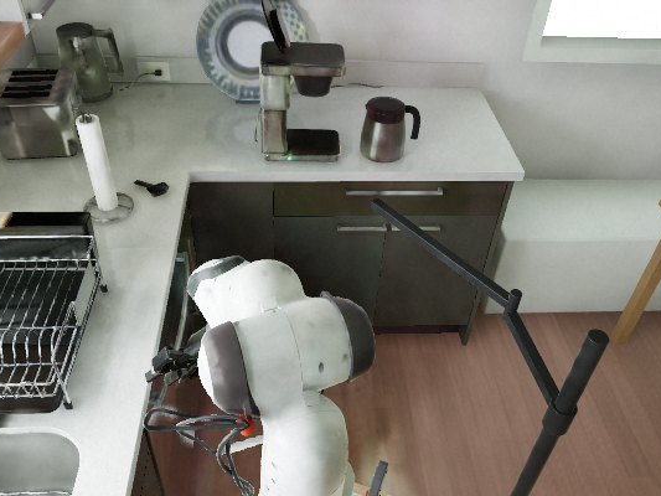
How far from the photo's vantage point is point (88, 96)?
226.5cm

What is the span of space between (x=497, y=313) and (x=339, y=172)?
4.007 feet

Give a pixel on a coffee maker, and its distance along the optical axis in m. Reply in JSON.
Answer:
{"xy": [283, 53], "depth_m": 1.836}

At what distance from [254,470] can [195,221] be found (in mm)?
909

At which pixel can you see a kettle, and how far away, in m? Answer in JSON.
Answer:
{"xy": [71, 40], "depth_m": 2.144}

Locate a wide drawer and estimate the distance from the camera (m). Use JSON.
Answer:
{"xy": [392, 194], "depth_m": 2.061}

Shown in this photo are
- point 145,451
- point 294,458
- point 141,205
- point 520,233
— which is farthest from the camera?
point 520,233

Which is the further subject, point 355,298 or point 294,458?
point 355,298

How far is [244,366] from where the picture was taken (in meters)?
0.691

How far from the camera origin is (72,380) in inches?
53.04

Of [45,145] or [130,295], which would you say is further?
[45,145]

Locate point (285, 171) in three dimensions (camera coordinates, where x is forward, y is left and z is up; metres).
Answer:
(2.000, 0.146, 0.249)

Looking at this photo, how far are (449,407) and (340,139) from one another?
1135 mm

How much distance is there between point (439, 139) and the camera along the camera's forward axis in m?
2.202

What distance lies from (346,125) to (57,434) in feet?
4.678

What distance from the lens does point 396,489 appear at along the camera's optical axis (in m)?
2.151

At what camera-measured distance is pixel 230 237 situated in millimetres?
2184

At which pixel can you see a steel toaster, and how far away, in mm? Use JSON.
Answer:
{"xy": [46, 129], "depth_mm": 1927}

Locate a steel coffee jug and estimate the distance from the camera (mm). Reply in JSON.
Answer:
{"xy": [381, 148], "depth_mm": 2029}

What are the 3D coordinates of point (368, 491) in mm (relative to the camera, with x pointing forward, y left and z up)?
(1299, -82, -518)

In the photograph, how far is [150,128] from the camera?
2.168m

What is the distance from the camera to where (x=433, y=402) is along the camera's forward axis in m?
2.434
